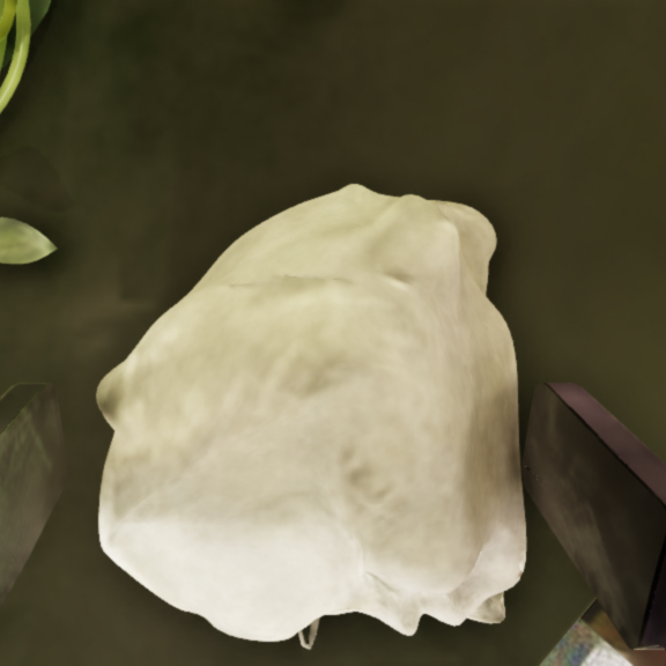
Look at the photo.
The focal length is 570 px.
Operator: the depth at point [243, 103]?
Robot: around 16.4 centimetres
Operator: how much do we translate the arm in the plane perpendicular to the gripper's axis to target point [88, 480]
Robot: left by 5.3 centimetres, down by 3.7 centimetres
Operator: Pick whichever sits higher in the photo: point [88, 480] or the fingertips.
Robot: the fingertips
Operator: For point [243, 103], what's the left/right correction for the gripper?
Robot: left by 1.3 centimetres
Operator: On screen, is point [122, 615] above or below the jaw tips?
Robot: below
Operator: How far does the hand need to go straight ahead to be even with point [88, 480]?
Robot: around 2.4 centimetres
